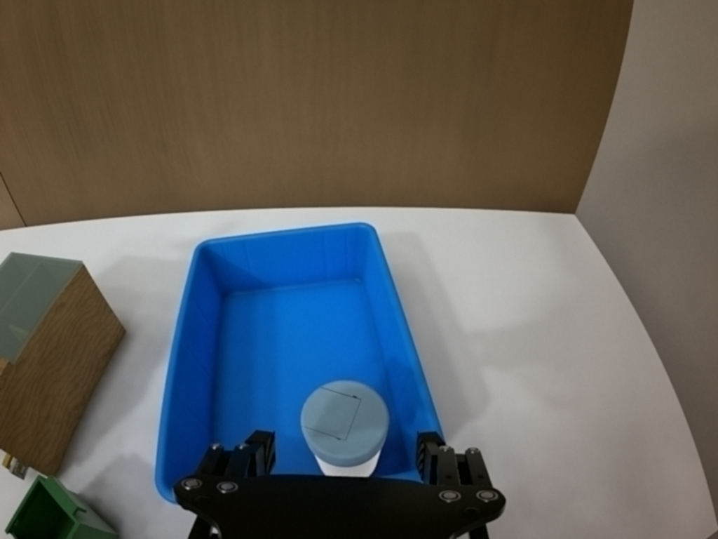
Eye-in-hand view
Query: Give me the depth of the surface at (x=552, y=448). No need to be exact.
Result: Roughly 24 cm.
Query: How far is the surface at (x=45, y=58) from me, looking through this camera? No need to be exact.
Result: It's about 29 cm away.
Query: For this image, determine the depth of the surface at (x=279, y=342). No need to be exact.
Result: 32 cm, roughly.
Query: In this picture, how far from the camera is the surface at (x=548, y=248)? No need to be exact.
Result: The camera is 43 cm from the surface at (x=548, y=248).
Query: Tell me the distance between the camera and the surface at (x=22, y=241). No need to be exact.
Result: The depth is 45 cm.
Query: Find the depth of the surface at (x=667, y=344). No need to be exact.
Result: I'd say 28 cm.
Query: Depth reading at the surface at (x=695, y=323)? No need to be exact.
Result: The surface at (x=695, y=323) sits about 24 cm away.
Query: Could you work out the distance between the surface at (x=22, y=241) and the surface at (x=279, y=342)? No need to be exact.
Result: My estimate is 58 cm.
